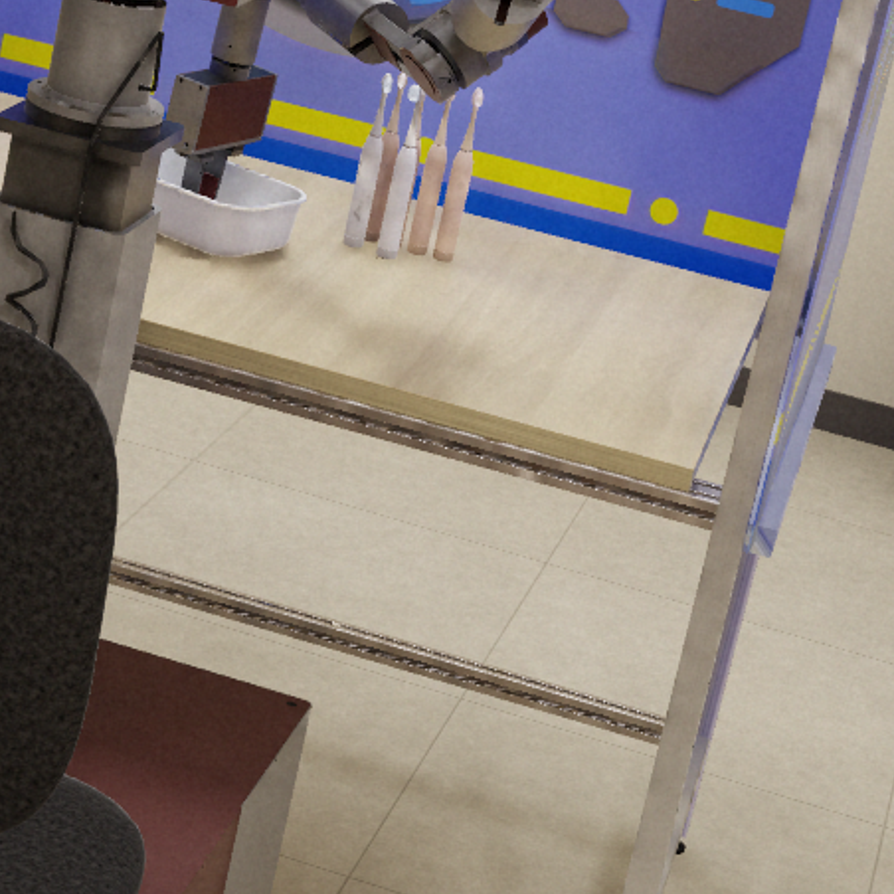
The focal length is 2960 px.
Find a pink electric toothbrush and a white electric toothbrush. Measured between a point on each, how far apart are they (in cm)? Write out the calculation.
Pink electric toothbrush: pixel (416, 238), depth ≈ 347.1 cm
White electric toothbrush: pixel (358, 212), depth ≈ 344.0 cm
Gap in the image plane ≈ 7.4 cm
Depth gap = 347.1 − 344.0 = 3.1 cm
Distance = √(gap in the image plane² + depth gap²) = √(7.4² + 3.1²) = 8.0 cm
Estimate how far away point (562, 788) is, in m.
3.917
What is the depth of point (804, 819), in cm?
397.2
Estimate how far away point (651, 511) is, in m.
2.935
